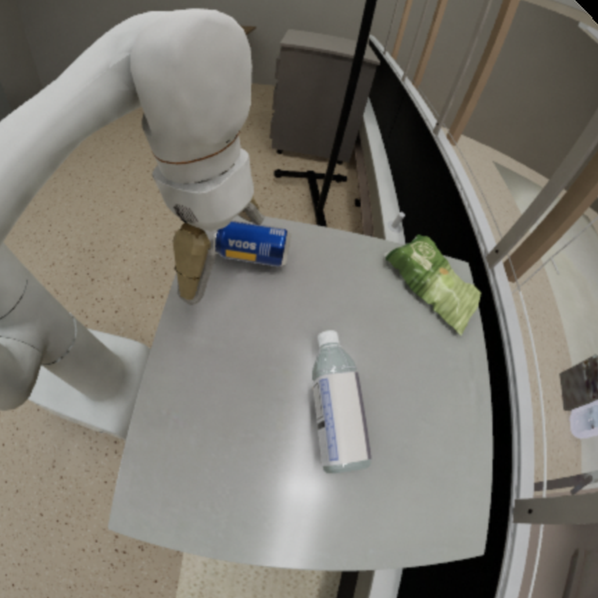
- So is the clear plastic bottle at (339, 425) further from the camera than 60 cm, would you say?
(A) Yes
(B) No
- (B)
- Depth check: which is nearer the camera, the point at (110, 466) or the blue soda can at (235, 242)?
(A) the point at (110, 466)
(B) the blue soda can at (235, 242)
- (B)
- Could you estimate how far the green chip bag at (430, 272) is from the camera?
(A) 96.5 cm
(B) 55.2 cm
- (B)
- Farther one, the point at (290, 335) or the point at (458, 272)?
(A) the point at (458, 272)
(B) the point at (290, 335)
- (A)
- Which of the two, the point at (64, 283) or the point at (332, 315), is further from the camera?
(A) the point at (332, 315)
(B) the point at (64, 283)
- (B)
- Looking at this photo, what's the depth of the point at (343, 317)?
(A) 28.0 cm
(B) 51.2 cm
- (B)
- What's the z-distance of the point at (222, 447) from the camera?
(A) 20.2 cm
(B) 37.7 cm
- (B)
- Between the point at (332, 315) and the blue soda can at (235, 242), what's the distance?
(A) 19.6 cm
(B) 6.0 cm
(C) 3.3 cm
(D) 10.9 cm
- (A)
